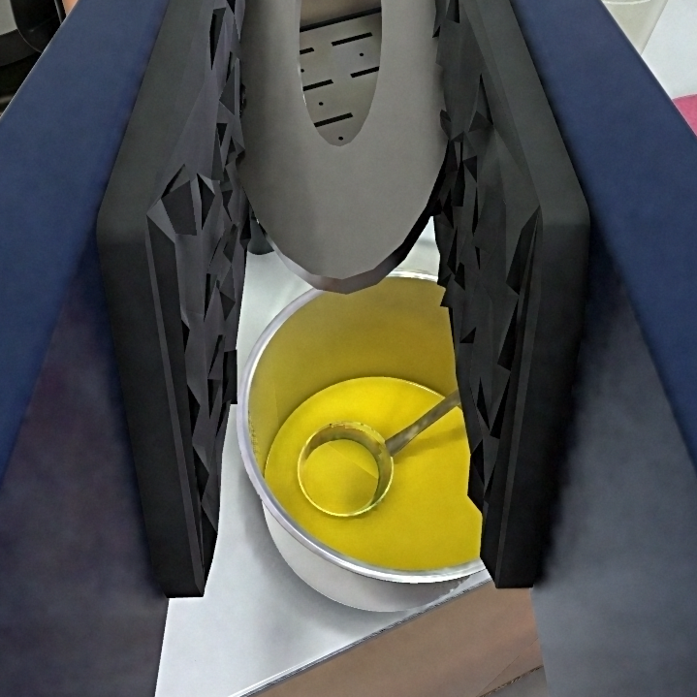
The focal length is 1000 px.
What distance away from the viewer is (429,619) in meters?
0.583

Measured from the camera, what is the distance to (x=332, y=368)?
501 millimetres

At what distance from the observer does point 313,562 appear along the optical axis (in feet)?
1.394

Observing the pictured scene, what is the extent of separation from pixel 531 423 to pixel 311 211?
0.093 ft

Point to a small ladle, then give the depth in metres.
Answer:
(358, 435), 0.500 metres

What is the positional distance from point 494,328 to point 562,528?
10mm

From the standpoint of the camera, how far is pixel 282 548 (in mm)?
459

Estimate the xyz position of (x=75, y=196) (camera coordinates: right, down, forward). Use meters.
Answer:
(-0.011, -0.006, 0.040)

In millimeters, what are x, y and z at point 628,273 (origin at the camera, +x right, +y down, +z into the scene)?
(10, -3, 36)

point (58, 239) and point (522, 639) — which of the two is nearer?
point (58, 239)

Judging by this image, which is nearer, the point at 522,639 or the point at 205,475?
the point at 205,475

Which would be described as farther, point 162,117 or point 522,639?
point 522,639

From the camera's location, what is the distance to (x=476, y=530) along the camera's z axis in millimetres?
486

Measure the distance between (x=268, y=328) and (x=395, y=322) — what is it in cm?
7.5

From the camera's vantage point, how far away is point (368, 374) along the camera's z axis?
1.697ft

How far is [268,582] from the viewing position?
0.479 metres

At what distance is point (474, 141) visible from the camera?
0.185ft

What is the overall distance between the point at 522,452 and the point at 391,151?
0.030 m
